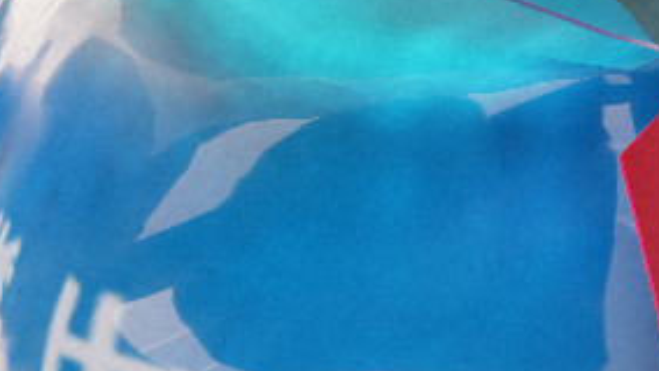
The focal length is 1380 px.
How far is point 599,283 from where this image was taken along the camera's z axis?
69 mm

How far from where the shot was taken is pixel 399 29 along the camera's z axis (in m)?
0.08

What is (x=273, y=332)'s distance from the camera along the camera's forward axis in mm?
81

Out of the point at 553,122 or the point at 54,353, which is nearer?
the point at 553,122

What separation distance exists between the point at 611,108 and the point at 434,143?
0.44 inches

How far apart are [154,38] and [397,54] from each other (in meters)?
0.02

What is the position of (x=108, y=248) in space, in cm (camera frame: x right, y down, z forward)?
(-1.4, 0.4, 8.9)

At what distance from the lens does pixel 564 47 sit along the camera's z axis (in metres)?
0.07

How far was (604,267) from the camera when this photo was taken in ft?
0.23

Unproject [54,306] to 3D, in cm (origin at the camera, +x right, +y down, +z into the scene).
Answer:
(-1.8, 0.8, 9.3)

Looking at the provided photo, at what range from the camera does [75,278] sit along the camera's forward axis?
9.1 centimetres

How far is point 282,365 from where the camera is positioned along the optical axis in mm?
81

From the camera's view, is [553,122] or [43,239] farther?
[43,239]

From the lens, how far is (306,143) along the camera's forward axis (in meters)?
0.08

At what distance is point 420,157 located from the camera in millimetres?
75

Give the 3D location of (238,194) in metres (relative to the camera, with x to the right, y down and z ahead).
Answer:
(-0.005, 0.001, 0.082)
